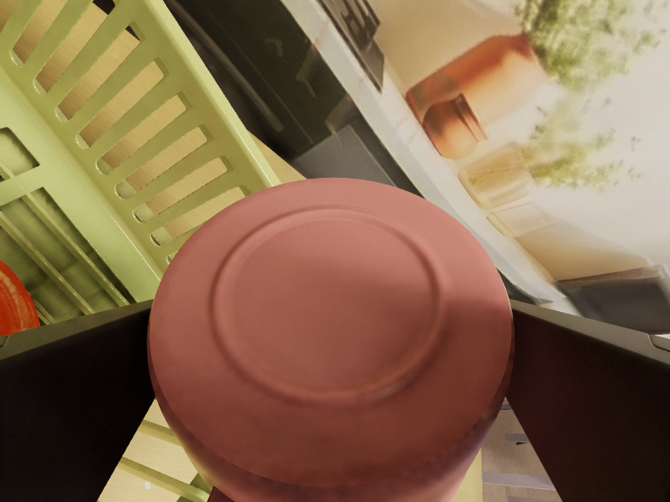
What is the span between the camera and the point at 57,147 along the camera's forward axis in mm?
292

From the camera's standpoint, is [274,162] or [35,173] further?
[274,162]

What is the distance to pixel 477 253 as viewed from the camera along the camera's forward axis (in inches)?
3.24

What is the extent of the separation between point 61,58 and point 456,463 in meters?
0.437

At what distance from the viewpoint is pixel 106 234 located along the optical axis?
30.2cm

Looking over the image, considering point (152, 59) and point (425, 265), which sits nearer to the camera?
point (425, 265)

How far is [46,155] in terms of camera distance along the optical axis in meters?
0.286

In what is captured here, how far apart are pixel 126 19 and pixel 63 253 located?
0.164 metres

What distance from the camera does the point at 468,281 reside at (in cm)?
7.8

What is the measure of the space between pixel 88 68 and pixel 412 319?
0.265 meters

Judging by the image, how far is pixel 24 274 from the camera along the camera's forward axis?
0.905ft

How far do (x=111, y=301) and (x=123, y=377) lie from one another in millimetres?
269

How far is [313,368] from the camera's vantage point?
0.221ft

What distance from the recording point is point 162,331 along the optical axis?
72 mm

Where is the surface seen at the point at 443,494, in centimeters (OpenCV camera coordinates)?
(1.9, 4.3, 7.4)

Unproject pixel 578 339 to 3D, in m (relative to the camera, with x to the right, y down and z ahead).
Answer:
(0.037, 0.013, 0.064)

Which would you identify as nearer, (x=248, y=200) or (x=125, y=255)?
(x=248, y=200)
